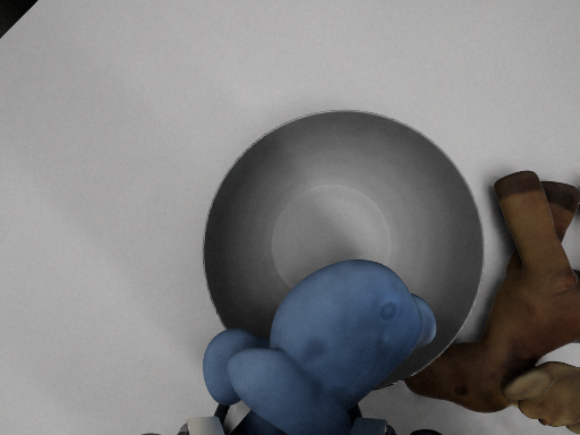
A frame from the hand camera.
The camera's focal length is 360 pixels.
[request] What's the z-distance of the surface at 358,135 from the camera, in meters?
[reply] 0.25 m
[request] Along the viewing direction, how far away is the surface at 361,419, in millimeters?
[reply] 143 mm
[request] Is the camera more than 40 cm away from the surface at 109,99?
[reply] no
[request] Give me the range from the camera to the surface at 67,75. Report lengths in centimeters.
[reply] 28 cm
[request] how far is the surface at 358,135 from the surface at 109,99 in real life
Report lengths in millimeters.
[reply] 195 mm
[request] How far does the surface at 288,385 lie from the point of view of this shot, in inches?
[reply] 5 in
